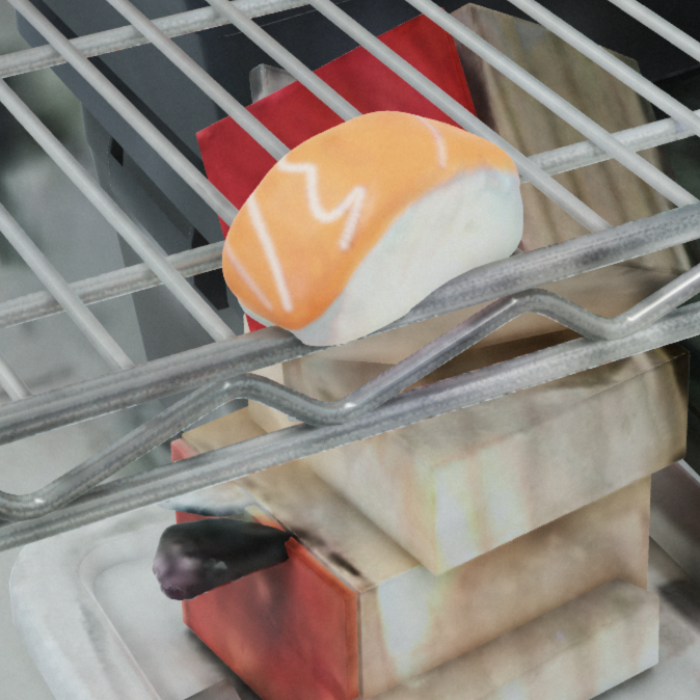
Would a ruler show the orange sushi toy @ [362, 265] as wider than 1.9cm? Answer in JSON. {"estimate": true}
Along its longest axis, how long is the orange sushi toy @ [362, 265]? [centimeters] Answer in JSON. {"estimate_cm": 5.7}
